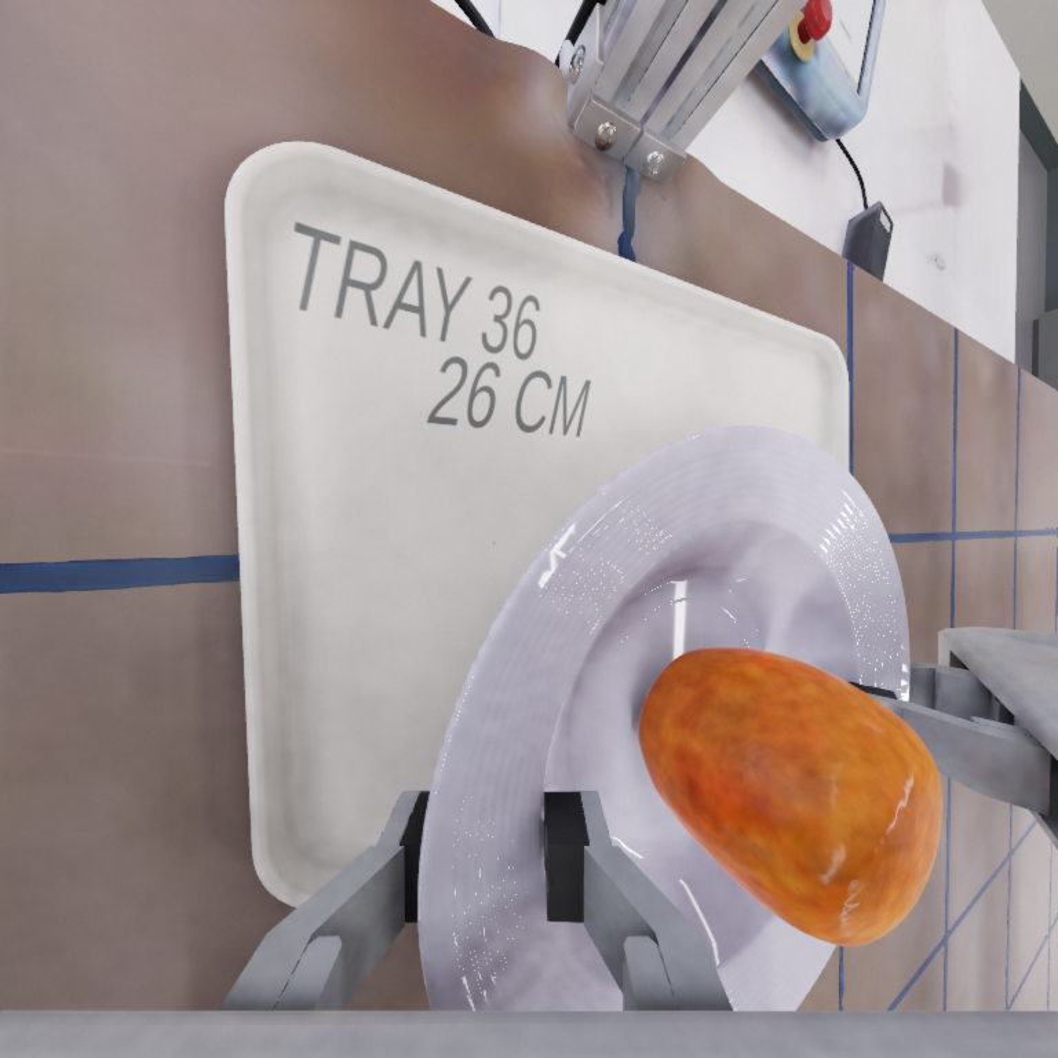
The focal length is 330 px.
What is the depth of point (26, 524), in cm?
9.9
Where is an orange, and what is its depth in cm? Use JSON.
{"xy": [756, 770], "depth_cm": 8.6}
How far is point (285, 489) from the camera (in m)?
0.121
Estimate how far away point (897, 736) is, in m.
0.084
